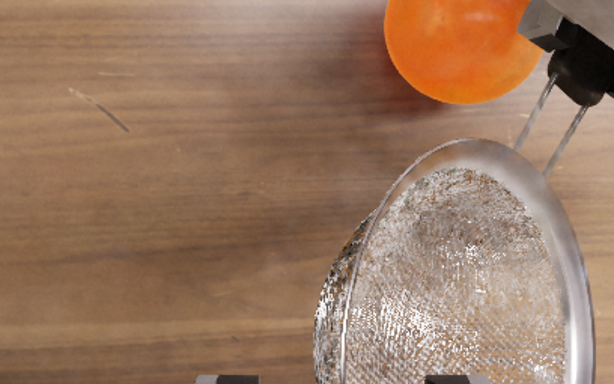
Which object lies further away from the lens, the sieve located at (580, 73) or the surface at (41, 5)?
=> The surface at (41, 5).
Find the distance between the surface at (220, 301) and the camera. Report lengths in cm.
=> 44.1 centimeters.
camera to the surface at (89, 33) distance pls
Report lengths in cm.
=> 42.0 centimeters.
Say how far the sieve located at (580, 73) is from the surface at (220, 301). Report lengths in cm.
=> 23.6 centimeters.
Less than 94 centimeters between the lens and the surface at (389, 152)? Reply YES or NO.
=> YES.
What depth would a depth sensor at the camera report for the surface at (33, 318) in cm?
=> 43.5 centimeters.
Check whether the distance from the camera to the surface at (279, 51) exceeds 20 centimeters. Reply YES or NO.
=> YES.
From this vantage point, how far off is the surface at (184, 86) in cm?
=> 42.6 centimeters.
